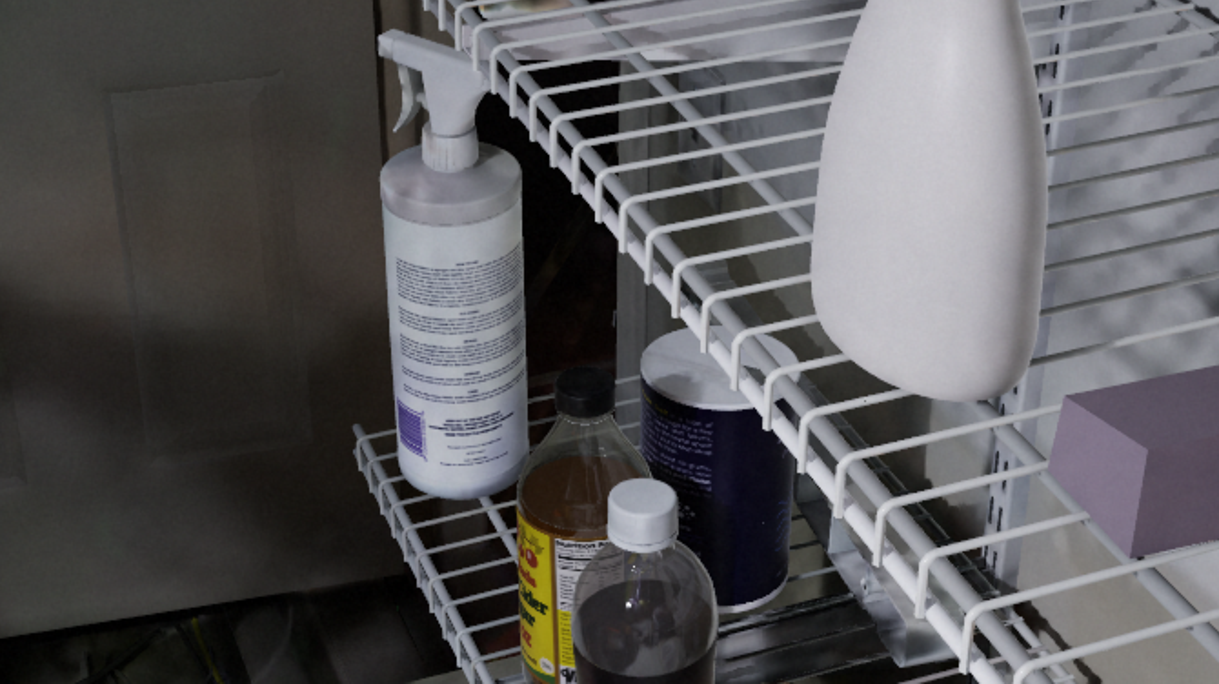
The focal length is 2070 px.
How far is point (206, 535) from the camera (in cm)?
272.9
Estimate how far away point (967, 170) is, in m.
0.609
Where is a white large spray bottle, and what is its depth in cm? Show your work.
Location: (430, 319)
Opposite edges: (389, 323), (525, 319)
Size in the image = sqrt((525 - 389)^2 + (323 - 319)^2) = 136 px
Real size: about 8.0 cm
Depth = focal length * real size / size in the image = 2070 * 8.0 / 136 = 121.8 cm
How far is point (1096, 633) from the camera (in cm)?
112.3
